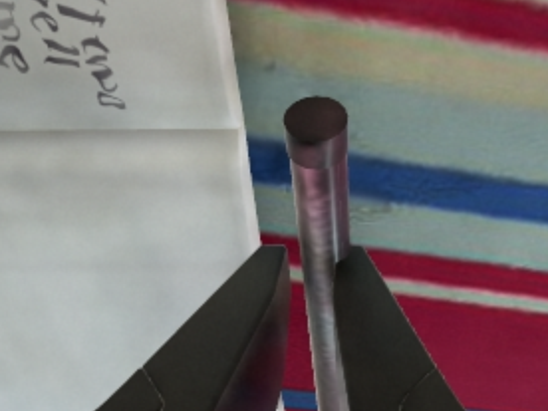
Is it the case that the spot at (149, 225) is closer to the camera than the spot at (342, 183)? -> No.
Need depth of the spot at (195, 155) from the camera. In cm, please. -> About 15.0 cm.
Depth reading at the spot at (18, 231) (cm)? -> About 16.7 cm.
